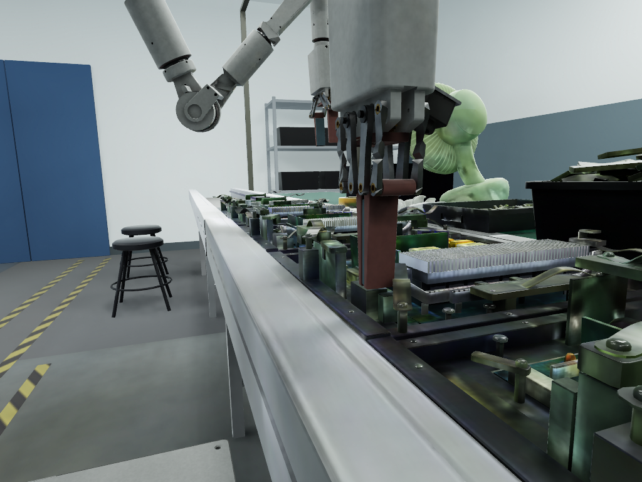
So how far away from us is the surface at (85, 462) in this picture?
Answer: From the viewpoint of this photo, the surface at (85, 462) is 127.9 cm away.
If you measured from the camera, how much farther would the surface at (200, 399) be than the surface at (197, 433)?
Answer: Compared with the surface at (197, 433), the surface at (200, 399) is farther from the lens by 21.9 cm.
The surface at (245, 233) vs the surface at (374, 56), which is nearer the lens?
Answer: Out of the surface at (245, 233) and the surface at (374, 56), closest to the camera is the surface at (374, 56).
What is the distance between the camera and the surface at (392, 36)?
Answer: The surface at (392, 36) appears at a camera distance of 21.8 cm.
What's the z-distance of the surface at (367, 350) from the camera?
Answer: Seen from the camera, the surface at (367, 350) lies at a depth of 22.6 cm.
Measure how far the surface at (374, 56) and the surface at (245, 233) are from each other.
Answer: The vector from the surface at (374, 56) to the surface at (245, 233) has a length of 51.1 cm.
